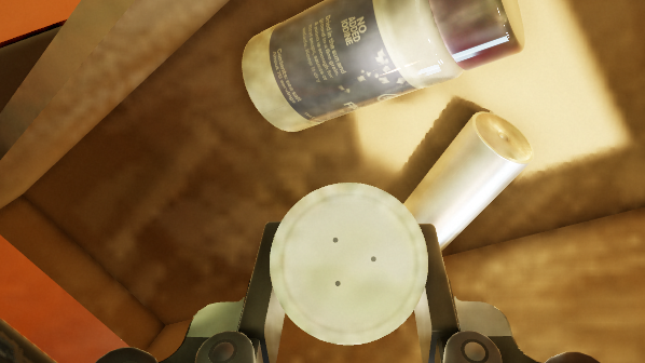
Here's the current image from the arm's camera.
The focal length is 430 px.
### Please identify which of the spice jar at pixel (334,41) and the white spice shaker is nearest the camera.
the white spice shaker

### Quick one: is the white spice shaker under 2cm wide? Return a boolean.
false

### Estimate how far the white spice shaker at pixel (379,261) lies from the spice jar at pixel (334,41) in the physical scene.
8.3cm

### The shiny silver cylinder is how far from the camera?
18.3cm

